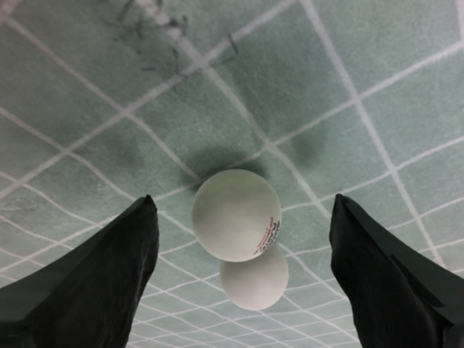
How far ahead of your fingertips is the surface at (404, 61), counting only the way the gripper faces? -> 0.010 metres
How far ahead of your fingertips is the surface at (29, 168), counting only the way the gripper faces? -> 0.029 metres
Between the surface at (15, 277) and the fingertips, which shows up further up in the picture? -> The fingertips
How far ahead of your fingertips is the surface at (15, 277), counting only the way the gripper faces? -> 0.069 metres
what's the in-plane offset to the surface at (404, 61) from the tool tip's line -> Right by 0.057 metres, up by 0.061 metres
